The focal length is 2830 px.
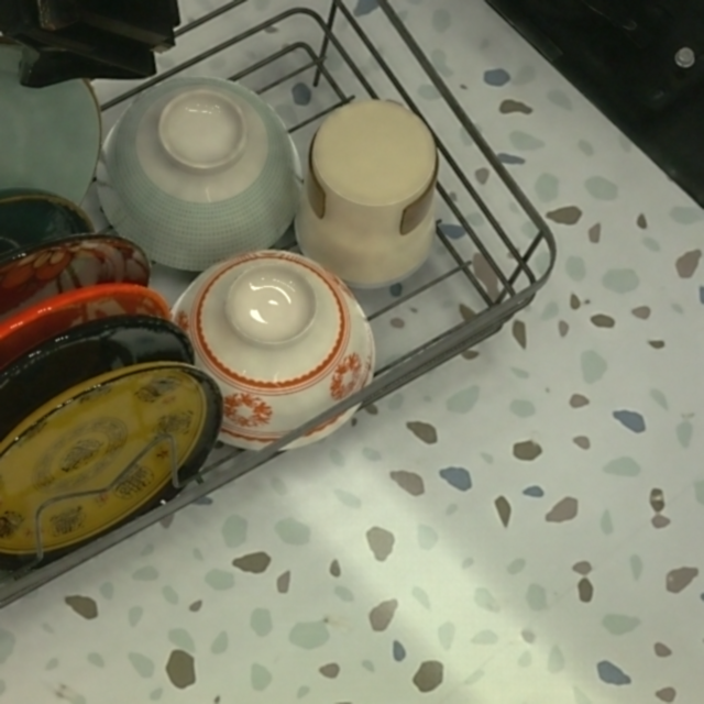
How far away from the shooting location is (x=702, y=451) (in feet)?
5.070

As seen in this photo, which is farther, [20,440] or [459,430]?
[459,430]

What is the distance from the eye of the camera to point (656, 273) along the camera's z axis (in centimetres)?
158.9

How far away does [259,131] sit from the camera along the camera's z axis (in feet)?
5.010

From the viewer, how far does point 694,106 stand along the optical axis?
1.631 metres

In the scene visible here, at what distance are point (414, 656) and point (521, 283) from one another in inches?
8.99

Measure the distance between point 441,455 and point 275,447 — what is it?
0.156m

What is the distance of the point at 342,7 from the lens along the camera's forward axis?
1552 millimetres

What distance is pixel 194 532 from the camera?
1505 mm

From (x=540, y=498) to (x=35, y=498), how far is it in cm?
27.5

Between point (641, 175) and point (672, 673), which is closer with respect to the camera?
point (672, 673)

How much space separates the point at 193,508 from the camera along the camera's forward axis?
1.511 m

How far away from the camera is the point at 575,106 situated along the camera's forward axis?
163.0cm

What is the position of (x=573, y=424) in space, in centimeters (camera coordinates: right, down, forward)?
(12.1, 3.9, 154.7)

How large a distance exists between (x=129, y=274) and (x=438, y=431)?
7.63 inches

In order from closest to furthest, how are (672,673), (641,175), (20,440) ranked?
(20,440) → (672,673) → (641,175)

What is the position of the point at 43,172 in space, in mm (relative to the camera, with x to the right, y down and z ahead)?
(-165, -96, 1511)
